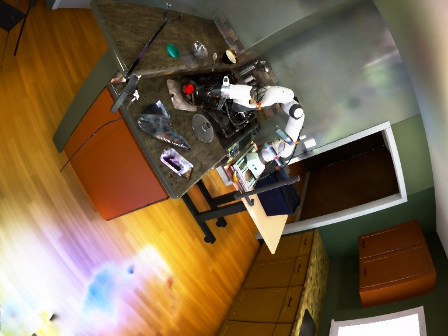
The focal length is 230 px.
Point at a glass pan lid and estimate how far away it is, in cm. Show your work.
Position in the image: (202, 122)
Edges: (195, 114), (209, 142)
Apparent size = sqrt((209 - 195)^2 + (142 - 114)^2) = 31 px
True size ≈ 19.4 cm
Distance = focal length * true size / apparent size = 230 * 19.4 / 31 = 143.9 cm
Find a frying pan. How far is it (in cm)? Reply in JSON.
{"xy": [199, 101], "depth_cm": 139.9}
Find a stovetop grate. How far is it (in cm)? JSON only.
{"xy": [237, 129], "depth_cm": 163.7}
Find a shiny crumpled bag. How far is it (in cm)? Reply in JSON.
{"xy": [157, 129], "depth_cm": 104.1}
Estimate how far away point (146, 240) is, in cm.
181.3
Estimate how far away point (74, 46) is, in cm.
168.7
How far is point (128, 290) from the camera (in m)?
1.497
